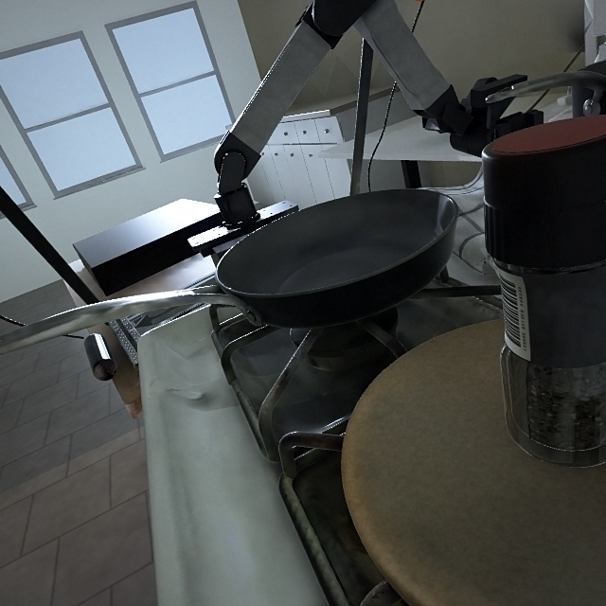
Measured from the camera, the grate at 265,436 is 10 inches away.
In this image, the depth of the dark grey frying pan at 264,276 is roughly 17 inches.
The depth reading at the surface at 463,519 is 6 inches.
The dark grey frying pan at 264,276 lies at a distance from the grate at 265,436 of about 8 inches.
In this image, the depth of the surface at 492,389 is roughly 8 inches.
